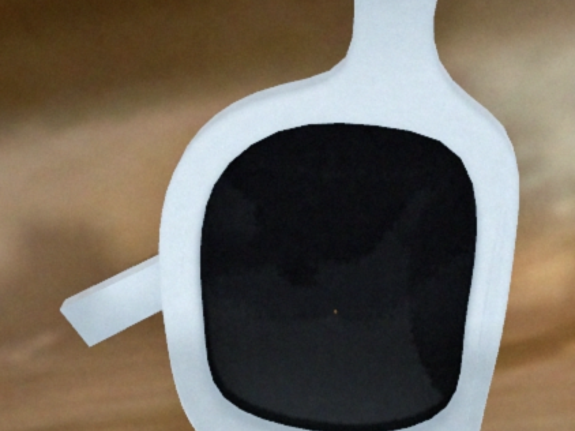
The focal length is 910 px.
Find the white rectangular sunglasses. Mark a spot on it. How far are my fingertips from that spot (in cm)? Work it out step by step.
Where the fingertips would meet: at (304, 373), depth ≈ 8.9 cm
White rectangular sunglasses: at (338, 397), depth ≈ 13.9 cm
Ahead = object depth - fingertip depth = 13.9 - 8.9 = 5.0 cm
Right of the fingertips ≈ 0.6 cm
Down from the fingertips ≈ 0.7 cm
Distance = sqrt(ahead^2 + right^2 + down^2) = sqrt(5.0^2 + 0.6^2 + 0.7^2) = 5.1 cm
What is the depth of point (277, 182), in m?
0.12
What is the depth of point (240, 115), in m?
0.11
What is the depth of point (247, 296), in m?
0.13
